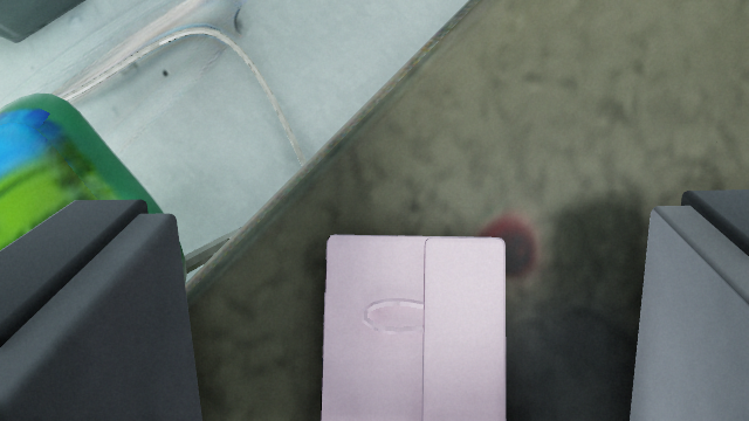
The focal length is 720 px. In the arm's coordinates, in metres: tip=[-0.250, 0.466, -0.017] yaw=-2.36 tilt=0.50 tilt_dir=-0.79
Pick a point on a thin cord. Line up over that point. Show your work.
Thin cord: pixel (221, 38)
Where the gripper would land: (411, 340)
Offset right in the image ≈ -0.094 m
Offset up in the image ≈ 0.151 m
Image right, in the arm's axes = (cos(yaw), sin(yaw)) = (cos(-2.36), sin(-2.36)) = (-0.710, -0.704)
Image up, in the arm's axes = (-sin(yaw), cos(yaw)) = (0.704, -0.710)
Move = offset right * image right + offset up * image up = -0.094 * (-0.710, -0.704) + 0.151 * (0.704, -0.710) = (0.173, -0.041) m
New position = tip + move = (-0.250, 0.466) + (0.173, -0.041) = (-0.077, 0.425) m
Length of the move = sqrt(0.173^2 + (-0.041)^2) = 0.178 m
Lined up before moving (within 0.02 m)? 0.178 >= 0.02, so no
